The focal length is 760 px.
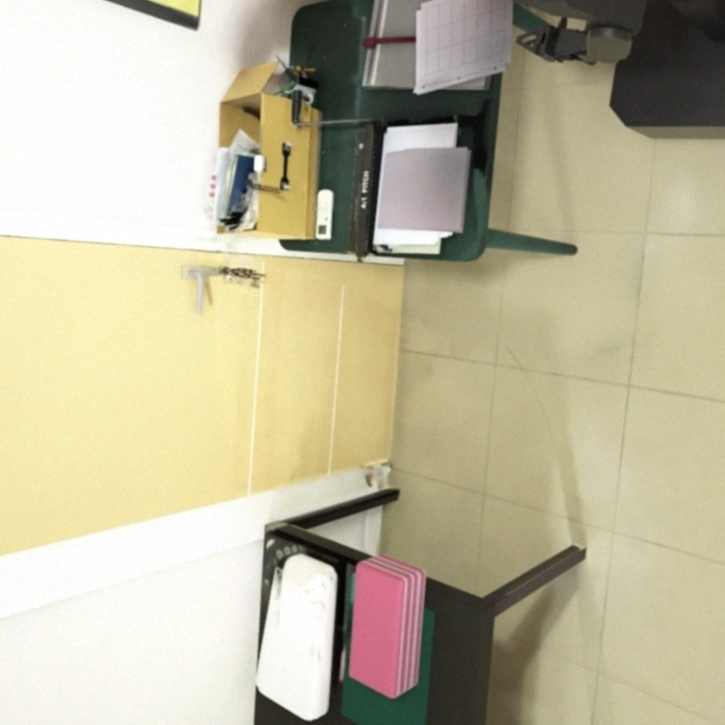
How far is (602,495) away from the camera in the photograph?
2616 millimetres

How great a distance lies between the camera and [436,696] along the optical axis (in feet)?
7.16

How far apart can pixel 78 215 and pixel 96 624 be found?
1191 mm

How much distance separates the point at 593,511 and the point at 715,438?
1.586ft

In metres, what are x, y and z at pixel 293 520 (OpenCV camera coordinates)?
(-0.245, 0.556, 2.684)

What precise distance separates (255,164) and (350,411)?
111.1 centimetres

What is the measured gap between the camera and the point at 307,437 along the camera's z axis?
2770 mm

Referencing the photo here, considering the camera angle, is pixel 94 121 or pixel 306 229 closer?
pixel 94 121

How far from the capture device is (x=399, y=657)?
2118 mm

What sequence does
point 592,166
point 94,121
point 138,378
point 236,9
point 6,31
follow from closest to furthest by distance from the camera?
point 6,31 < point 94,121 < point 138,378 < point 236,9 < point 592,166

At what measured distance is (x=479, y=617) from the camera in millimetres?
2076

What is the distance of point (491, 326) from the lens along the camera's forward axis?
112.37 inches

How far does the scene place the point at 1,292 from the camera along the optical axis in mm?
1841

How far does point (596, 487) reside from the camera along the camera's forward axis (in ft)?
8.62

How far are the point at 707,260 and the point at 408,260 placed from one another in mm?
1141

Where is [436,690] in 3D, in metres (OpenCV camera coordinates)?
(0.208, 0.930, 2.182)

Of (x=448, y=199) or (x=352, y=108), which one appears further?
(x=352, y=108)
